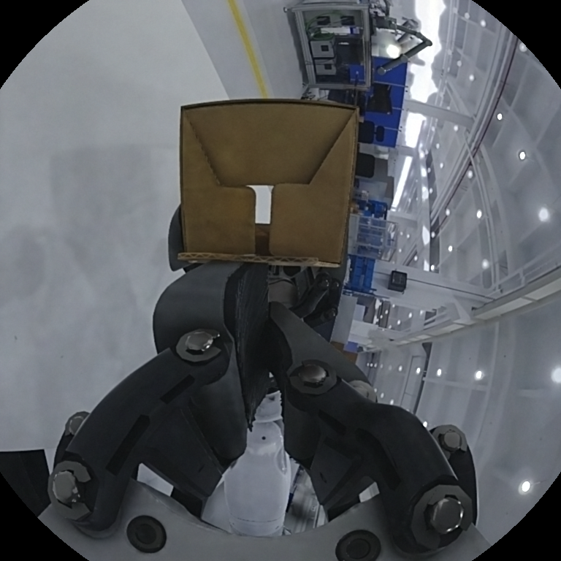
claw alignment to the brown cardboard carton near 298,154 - 0.5 inches right; 2.4 inches up
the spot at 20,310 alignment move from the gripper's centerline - 9.1 inches left; 0.9 inches down
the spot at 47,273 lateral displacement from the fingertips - 8.5 inches left
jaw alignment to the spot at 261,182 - 0.2 inches left; 1.9 inches up
